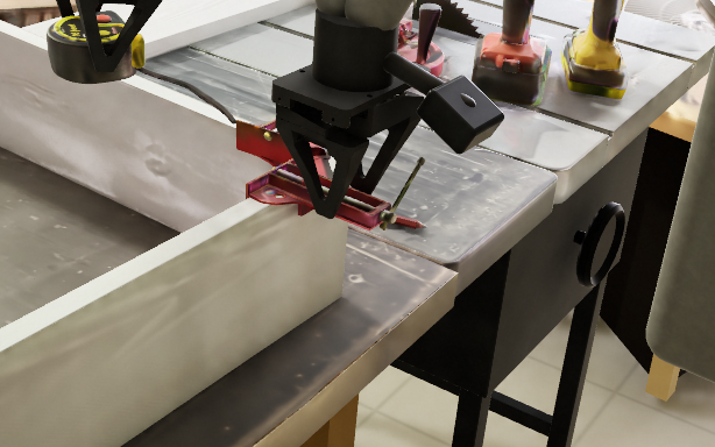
Estimate the distance between the camera and the tape measure seen at (73,55). [millimetres] Reply in plain English. -> Approximately 934 mm.
How far from the tape measure seen at (73,55) is pixel (239,284) in millimetres? Reply in plain English. -> 231 mm or so.
Looking at this photo, would you say pixel (239,284) is nearer to the camera than pixel (503,37)? Answer yes or no. -> Yes
